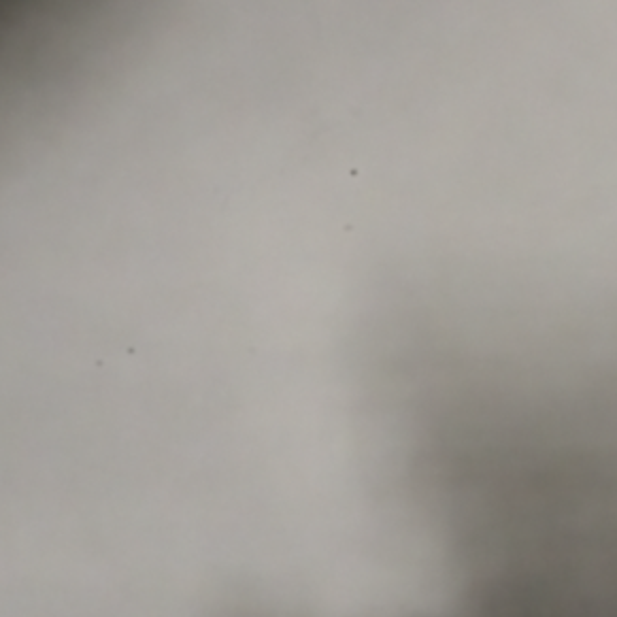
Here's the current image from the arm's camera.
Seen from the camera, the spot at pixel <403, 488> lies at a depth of 4.2 inches.
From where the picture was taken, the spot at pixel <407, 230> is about 4.3 inches away.
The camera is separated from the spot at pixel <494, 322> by 4.1 inches.
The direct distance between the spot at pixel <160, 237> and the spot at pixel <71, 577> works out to 2.9 inches.
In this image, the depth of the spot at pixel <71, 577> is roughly 4.9 inches.
